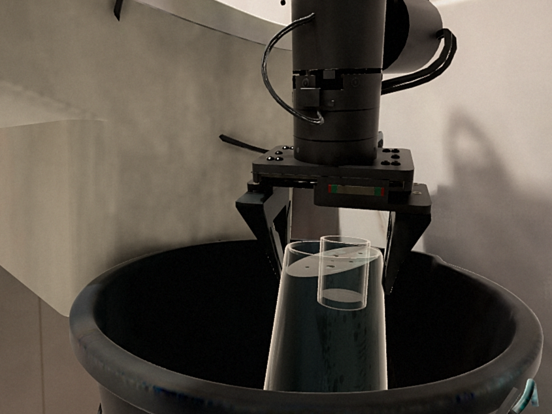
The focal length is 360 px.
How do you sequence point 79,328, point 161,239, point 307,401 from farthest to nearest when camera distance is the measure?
point 161,239, point 79,328, point 307,401

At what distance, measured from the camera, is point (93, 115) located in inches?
9.75

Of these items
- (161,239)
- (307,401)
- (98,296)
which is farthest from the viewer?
(161,239)

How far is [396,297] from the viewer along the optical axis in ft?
1.05

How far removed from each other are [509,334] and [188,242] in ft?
0.80

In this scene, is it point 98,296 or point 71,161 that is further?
point 71,161

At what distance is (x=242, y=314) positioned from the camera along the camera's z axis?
34.5cm

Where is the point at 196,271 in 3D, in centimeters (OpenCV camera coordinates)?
(-7.0, 5.7, 31.9)

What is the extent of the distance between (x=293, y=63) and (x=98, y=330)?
17.8cm

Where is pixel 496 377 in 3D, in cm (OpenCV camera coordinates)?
(7.7, 6.0, 12.6)

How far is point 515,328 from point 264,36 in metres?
0.30

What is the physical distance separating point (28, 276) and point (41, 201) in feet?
0.29

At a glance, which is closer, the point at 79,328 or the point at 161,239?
the point at 79,328

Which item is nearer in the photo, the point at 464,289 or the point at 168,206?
the point at 464,289

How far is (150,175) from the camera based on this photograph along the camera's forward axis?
11.17 inches

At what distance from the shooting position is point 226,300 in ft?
1.11

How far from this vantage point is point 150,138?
280 millimetres

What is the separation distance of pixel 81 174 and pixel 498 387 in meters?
0.27

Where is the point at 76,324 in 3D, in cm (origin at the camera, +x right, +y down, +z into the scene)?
(-8.8, 5.2, 16.1)

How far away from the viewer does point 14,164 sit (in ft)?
1.14

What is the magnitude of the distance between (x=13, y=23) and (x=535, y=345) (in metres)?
0.31

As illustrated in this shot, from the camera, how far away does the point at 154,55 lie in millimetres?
272

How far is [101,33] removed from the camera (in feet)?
0.79
